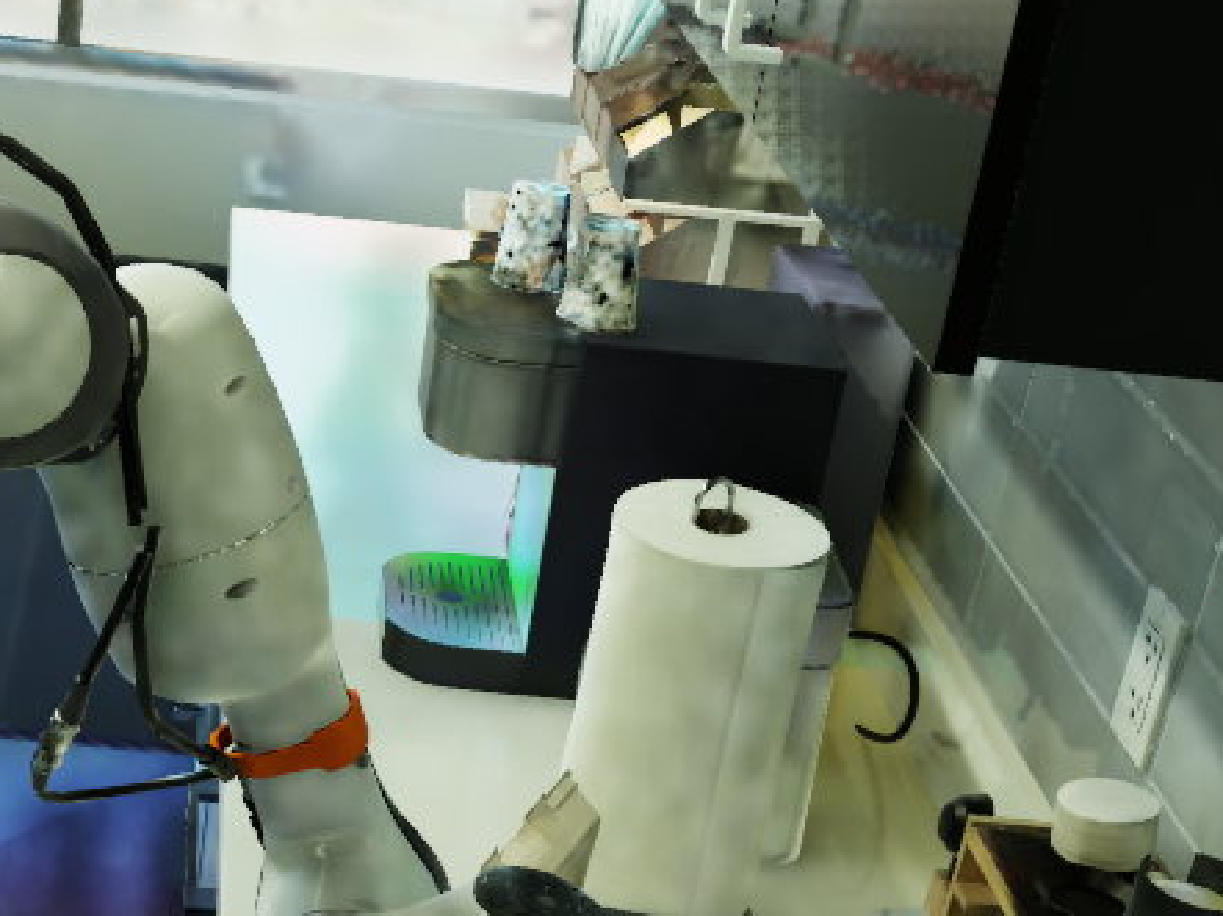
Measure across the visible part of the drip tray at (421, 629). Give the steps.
Real size ≈ 12.7 cm
Edge pixels: (376, 613), (520, 627)
Size in pixels = √((520 - 376)² + (627 - 613)²) = 145 px
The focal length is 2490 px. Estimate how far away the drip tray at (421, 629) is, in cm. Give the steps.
Distance = focal length × real size / size in pixels = 2490 × 12.7 / 145 = 218.1 cm
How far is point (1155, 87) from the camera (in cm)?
108.2
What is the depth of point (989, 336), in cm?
113.1
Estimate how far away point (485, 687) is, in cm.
214.2
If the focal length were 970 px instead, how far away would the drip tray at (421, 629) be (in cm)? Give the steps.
Distance = focal length × real size / size in pixels = 970 × 12.7 / 145 = 85.0 cm
